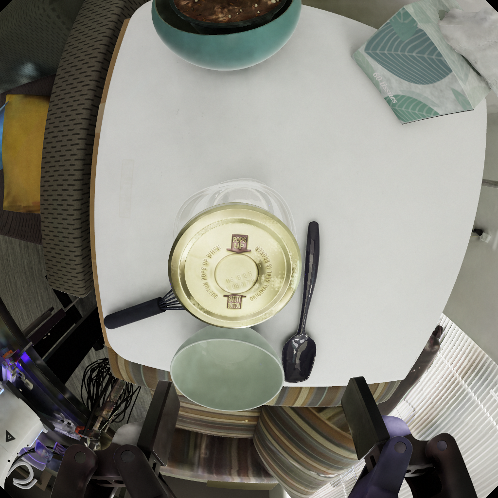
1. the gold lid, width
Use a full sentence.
To fit around the gold lid, the fingers should spread 6.5 centimeters.
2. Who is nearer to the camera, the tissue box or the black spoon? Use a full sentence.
Looking at the tissue box and the black spoon, what sits nearer the lens is the tissue box.
